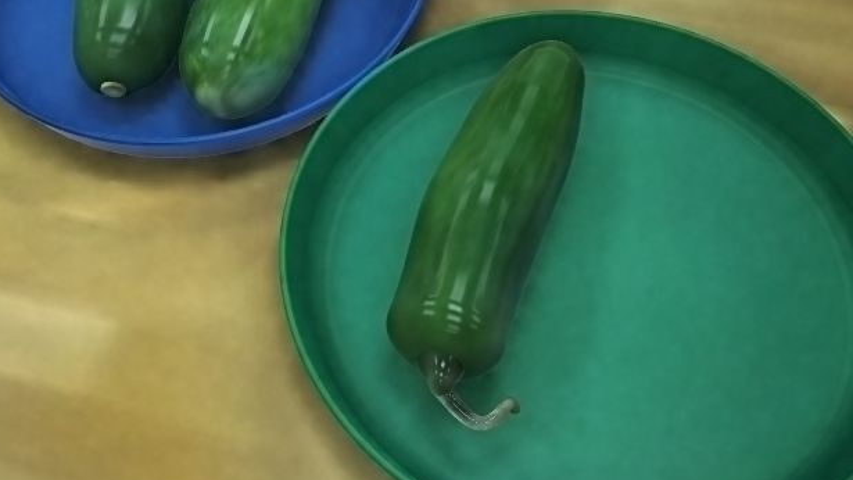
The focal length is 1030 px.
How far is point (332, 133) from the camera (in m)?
0.343
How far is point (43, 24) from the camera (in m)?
0.405
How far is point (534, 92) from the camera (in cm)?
32.6
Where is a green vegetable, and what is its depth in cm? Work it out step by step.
Location: (452, 280)
Edge pixels: (417, 214), (542, 240)
Size in pixels = sqrt((542 - 417)^2 + (240 - 214)^2) = 128 px
True size: about 3.7 cm
Distance = focal length * true size / size in pixels = 1030 * 3.7 / 128 = 29.8 cm
